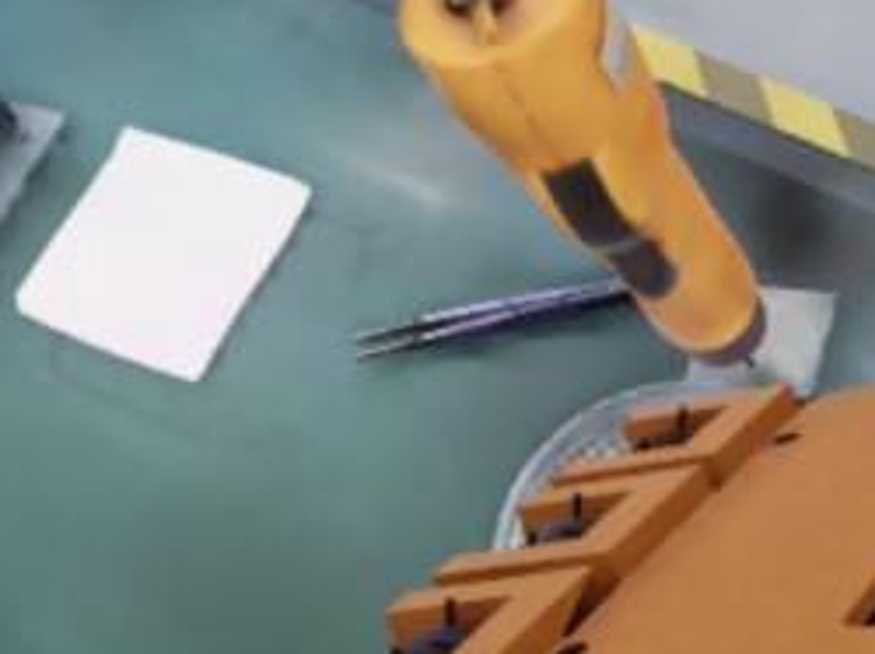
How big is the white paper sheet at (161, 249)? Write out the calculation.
Actual size ~ 8.9 cm
Opposite edges: (101, 346), (222, 153)
Size in pixels = sqrt((222 - 101)**2 + (346 - 153)**2) = 228 px
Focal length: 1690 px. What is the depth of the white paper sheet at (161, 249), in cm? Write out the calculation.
Depth = focal length * actual size / size in pixels = 1690 * 8.9 / 228 = 66.0 cm
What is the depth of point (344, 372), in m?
0.589
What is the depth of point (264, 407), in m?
0.591
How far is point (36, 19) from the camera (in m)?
0.709
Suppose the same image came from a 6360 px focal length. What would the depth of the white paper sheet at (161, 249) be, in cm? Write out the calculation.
Depth = focal length * actual size / size in pixels = 6360 * 8.9 / 228 = 248.3 cm
